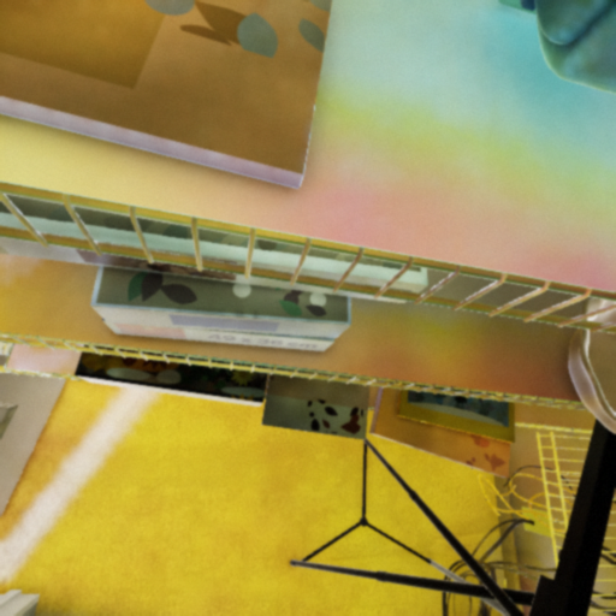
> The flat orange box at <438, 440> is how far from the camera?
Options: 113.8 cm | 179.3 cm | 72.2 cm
72.2 cm
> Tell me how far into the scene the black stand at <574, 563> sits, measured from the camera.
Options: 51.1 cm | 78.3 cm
51.1 cm
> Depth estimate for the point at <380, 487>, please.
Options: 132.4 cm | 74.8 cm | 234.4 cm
132.4 cm
